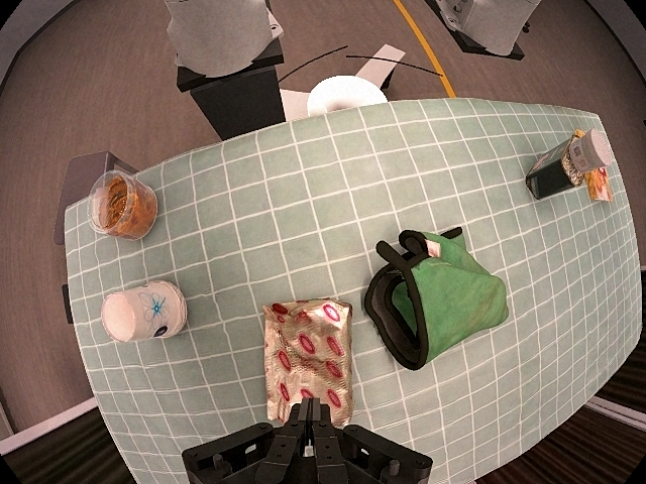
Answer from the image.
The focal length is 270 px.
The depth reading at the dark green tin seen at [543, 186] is 29.4 centimetres.
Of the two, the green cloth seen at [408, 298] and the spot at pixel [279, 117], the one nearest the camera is the green cloth seen at [408, 298].
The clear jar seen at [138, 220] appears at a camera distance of 27.5 centimetres.
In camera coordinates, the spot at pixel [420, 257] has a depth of 23.1 centimetres.
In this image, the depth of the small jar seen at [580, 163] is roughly 22.6 centimetres.
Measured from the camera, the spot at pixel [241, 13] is 24.5 centimetres away.
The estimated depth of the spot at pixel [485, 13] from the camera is 27.9 centimetres.
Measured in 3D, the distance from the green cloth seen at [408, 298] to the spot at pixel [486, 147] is 25.5 centimetres.
